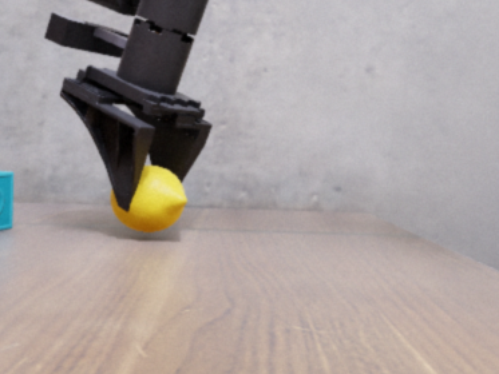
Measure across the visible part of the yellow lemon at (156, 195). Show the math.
Actual size ≈ 6.2 cm
Edge pixels: (120, 221), (179, 181)
Size in pixels = √((179 - 120)² + (221 - 181)²) = 71 px
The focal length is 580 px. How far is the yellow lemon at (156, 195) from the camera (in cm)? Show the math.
Distance = focal length × actual size / size in pixels = 580 × 6.2 / 71 = 50.6 cm
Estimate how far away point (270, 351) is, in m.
0.222
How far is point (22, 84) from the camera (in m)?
0.844
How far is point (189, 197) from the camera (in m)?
0.803
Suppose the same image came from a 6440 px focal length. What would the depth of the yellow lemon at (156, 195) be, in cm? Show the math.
Distance = focal length × actual size / size in pixels = 6440 × 6.2 / 71 = 562.4 cm
